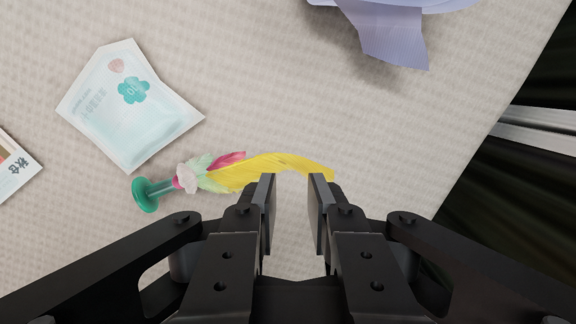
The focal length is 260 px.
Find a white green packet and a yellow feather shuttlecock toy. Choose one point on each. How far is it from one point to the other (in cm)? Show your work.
White green packet: at (138, 121), depth: about 23.0 cm
Yellow feather shuttlecock toy: at (223, 178), depth: about 25.0 cm
Difference across the image: about 8.8 cm
Depth difference = 25.0 - 23.0 = 2.0 cm
Total distance = sqrt(difference across the image^2 + depth difference^2) = sqrt(8.8^2 + 2.0^2) = 9.0 cm
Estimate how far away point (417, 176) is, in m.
0.262
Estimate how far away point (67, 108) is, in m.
0.233
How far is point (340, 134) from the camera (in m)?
0.249
